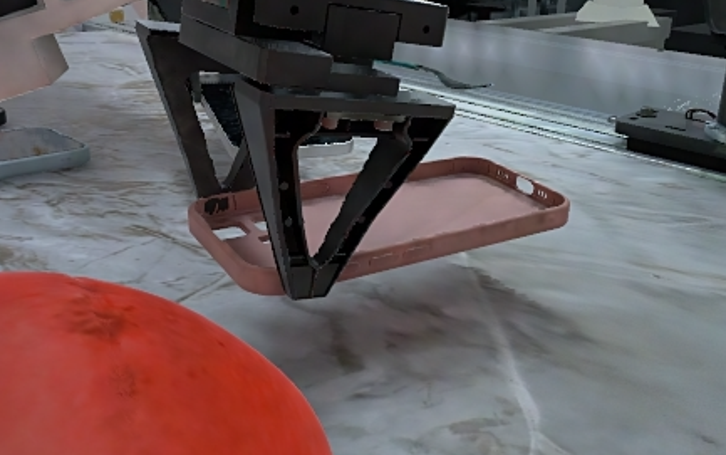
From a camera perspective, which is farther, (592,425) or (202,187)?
(202,187)

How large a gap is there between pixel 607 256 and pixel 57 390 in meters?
0.310

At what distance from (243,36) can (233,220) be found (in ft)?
0.364

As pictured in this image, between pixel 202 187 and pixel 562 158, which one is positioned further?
pixel 562 158

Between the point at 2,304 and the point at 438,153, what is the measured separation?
0.433 metres

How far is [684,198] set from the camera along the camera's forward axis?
0.461 meters

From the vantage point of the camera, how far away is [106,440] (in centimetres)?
11.5

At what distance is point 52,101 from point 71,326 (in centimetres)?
58.7

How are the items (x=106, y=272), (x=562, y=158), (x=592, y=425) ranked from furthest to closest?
1. (x=562, y=158)
2. (x=106, y=272)
3. (x=592, y=425)

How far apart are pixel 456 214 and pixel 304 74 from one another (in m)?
0.135

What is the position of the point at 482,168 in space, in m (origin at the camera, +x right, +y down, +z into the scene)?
(0.060, -0.029, 0.372)

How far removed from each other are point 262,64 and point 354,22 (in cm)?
3.3

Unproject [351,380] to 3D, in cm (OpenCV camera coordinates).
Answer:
(-0.3, 5.4, 27.5)

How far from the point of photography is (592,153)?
1.814 ft

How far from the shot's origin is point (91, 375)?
124mm

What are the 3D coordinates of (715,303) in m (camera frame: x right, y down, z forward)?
(0.160, 0.034, 0.330)

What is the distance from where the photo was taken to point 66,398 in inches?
4.68

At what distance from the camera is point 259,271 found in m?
0.254

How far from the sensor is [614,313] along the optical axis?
32.2 cm

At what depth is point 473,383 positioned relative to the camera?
27.2cm

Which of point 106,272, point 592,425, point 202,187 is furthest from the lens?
point 106,272

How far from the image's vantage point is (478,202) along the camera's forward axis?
33.9 centimetres
